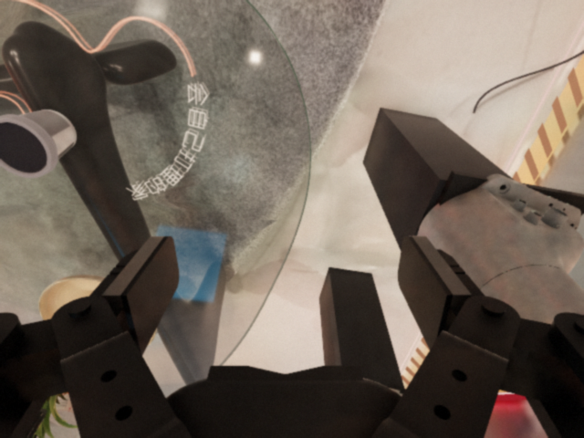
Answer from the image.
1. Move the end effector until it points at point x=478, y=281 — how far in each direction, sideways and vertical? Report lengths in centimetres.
Right 20.9 centimetres and down 15.2 centimetres
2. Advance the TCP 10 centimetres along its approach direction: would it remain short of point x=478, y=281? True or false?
True
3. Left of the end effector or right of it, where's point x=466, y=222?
Right
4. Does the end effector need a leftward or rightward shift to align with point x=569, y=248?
Right
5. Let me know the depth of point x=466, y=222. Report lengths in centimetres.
Roughly 42.6 centimetres
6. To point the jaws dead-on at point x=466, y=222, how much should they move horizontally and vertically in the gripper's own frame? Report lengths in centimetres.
Right 22.4 centimetres and down 11.5 centimetres
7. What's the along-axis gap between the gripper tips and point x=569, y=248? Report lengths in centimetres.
Roughly 23.9 centimetres
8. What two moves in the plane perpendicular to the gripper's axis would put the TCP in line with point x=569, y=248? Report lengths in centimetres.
Right 34.0 centimetres and down 13.7 centimetres
